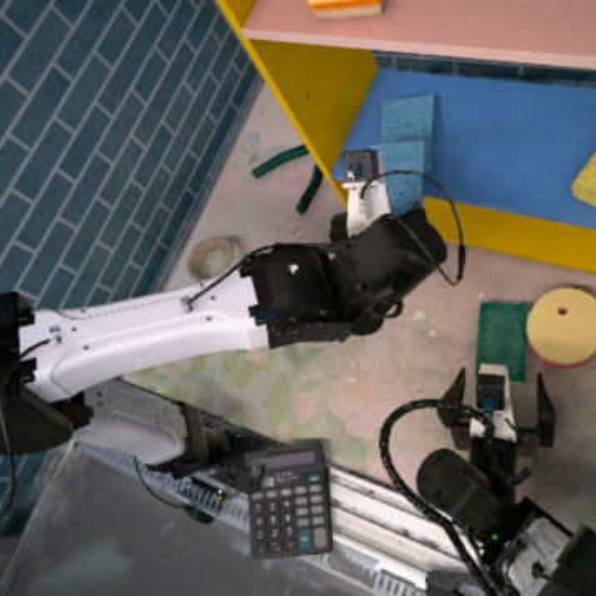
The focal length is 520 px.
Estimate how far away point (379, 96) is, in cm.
79.5
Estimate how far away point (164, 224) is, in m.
1.008
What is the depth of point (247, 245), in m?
0.943
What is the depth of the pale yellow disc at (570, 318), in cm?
72.2
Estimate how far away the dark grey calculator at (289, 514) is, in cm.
69.3
